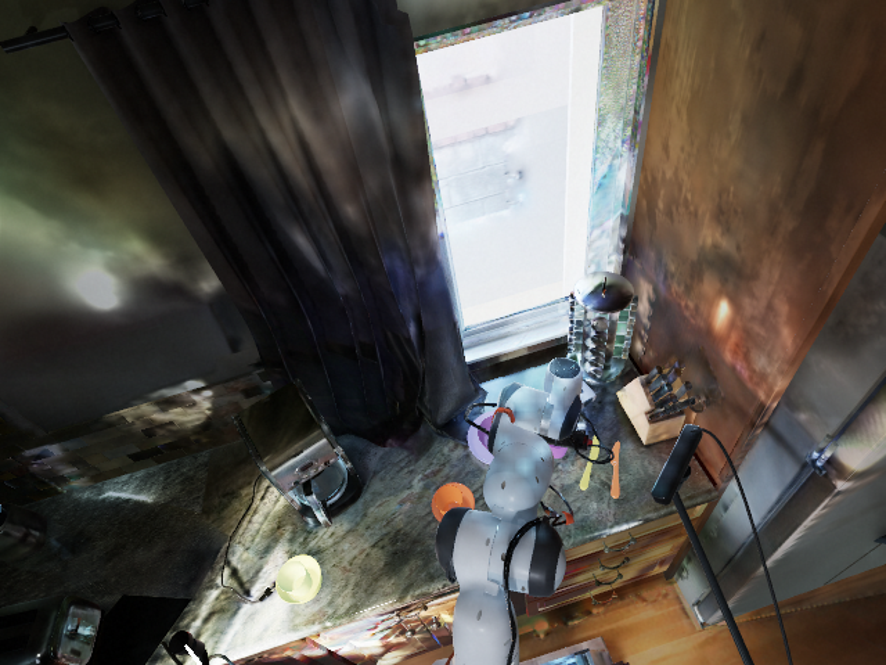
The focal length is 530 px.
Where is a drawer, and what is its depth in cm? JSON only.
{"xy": [548, 601], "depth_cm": 188.0}
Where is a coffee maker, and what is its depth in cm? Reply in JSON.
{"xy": [270, 439], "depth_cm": 131.1}
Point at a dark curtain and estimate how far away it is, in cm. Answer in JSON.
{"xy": [316, 261], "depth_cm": 120.7}
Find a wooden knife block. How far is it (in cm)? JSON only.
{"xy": [663, 427], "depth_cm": 147.1}
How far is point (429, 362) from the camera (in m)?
1.521
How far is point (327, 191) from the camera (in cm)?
113.2
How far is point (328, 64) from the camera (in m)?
0.941
